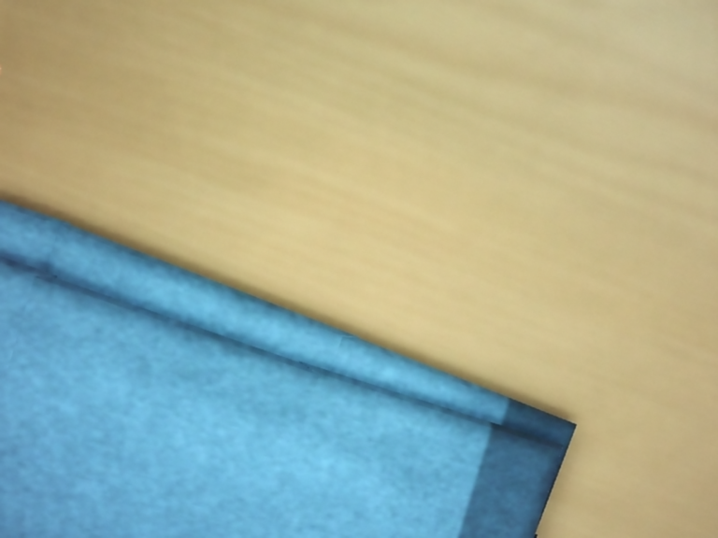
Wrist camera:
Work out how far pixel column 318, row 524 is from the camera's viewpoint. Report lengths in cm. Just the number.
19.6
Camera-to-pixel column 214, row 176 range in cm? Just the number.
19.0
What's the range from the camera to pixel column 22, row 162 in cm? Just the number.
18.2
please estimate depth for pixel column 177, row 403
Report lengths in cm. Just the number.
18.6
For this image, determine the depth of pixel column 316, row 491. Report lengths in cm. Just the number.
19.4
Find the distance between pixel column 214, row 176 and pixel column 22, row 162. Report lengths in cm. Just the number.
5.0
